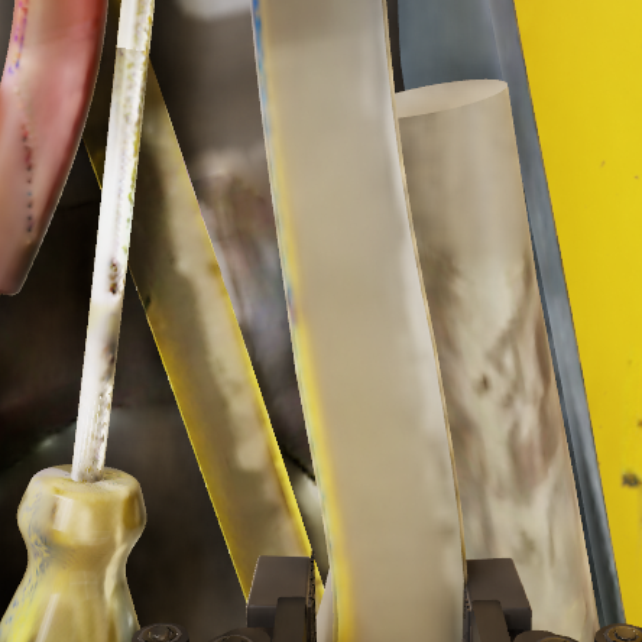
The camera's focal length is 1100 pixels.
the screwdriver at pixel <54, 638> depth from viewpoint	209mm
Euclidean distance the red handled pliers at pixel <46, 138> to the screwdriver at pixel <54, 638>	93mm
the spot at pixel <9, 632> distance from viewpoint	214mm
depth reading for the red handled pliers at pixel <46, 138>	196mm
estimated depth of the spot at pixel <339, 262>	157mm
